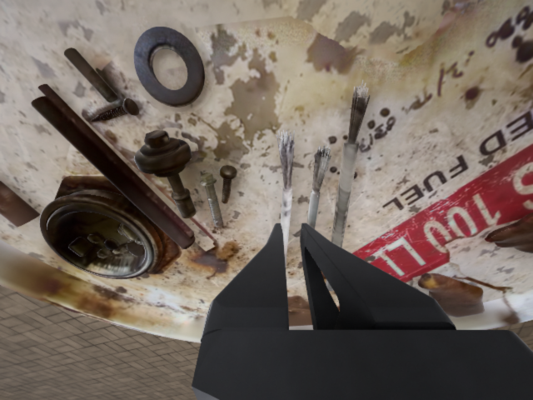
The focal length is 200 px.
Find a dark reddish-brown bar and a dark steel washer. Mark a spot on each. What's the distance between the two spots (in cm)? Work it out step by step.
Dark reddish-brown bar: at (60, 109), depth ≈ 9.4 cm
Dark steel washer: at (195, 74), depth ≈ 8.9 cm
Gap across the image ≈ 6.5 cm
Depth gap = 9.4 − 8.9 = 0.5 cm
Straight-line distance = √(gap across the image² + depth gap²) = √(6.5² + 0.5²) = 6.5 cm
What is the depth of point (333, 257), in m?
0.07
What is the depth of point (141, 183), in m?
0.11
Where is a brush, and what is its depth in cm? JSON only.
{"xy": [287, 167], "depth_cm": 10.9}
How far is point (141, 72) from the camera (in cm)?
8.9
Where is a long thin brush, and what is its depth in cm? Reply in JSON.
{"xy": [349, 162], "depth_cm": 10.6}
